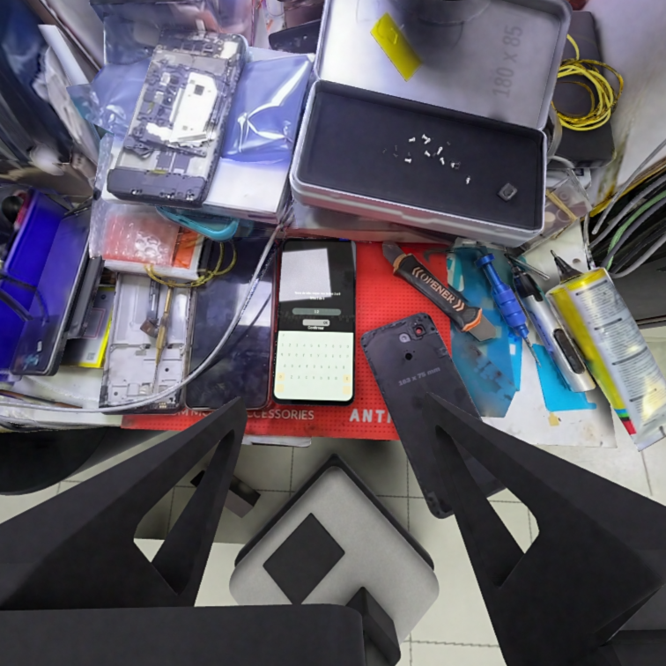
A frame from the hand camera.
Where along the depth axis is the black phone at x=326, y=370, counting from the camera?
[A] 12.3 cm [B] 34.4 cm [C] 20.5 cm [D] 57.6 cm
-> [C]
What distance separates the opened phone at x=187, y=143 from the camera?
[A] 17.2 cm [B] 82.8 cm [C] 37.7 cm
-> [A]
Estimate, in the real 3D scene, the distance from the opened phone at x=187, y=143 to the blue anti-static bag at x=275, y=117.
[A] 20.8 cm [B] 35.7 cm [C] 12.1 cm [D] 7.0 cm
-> [D]
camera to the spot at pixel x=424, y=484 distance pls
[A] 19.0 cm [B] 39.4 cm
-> [A]
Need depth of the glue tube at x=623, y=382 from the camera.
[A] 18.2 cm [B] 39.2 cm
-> [A]
